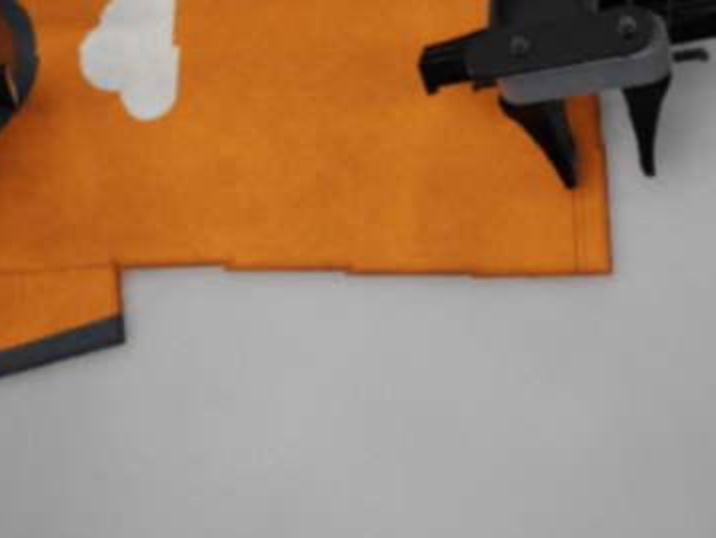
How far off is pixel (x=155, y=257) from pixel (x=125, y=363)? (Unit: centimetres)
6.3

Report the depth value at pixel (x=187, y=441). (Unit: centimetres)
59.5

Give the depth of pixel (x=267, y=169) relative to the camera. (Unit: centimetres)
63.4

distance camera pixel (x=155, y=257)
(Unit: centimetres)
62.9

